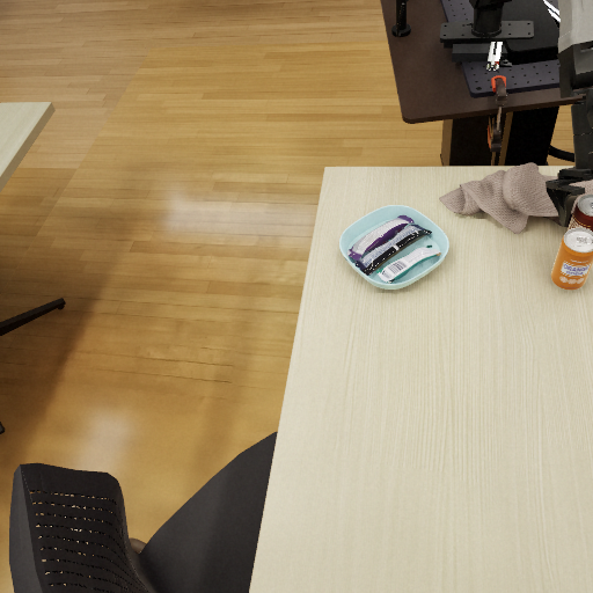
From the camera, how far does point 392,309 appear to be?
1.07 metres

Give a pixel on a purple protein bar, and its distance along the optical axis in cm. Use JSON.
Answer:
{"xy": [371, 244], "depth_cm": 113.3}

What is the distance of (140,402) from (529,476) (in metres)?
1.28

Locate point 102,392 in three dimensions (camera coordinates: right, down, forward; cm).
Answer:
(-61.4, 30.2, 188.5)

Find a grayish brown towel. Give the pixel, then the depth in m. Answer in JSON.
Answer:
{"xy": [506, 197], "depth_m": 1.135}

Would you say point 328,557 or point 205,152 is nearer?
point 328,557

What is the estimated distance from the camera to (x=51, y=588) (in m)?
0.74

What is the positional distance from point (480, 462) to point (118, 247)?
1758 millimetres

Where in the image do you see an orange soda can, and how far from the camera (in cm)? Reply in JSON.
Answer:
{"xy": [580, 254], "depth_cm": 96.5}

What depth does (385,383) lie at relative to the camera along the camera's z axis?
0.98 meters

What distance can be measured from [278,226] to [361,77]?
39.80 inches

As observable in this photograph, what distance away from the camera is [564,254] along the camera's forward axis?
98.6 cm

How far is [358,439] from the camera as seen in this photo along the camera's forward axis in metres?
0.93

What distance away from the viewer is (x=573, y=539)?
800 mm

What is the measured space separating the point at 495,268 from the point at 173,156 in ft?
6.05

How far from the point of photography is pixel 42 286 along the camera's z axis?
2.21m

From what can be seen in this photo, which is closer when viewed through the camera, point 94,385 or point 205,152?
point 94,385

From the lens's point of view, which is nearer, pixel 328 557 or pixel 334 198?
pixel 328 557

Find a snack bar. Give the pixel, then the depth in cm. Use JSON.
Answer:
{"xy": [422, 256], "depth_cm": 109.9}

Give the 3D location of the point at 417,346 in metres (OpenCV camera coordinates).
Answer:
(0.206, 0.086, 1.014)

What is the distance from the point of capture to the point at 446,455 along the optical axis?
2.927ft
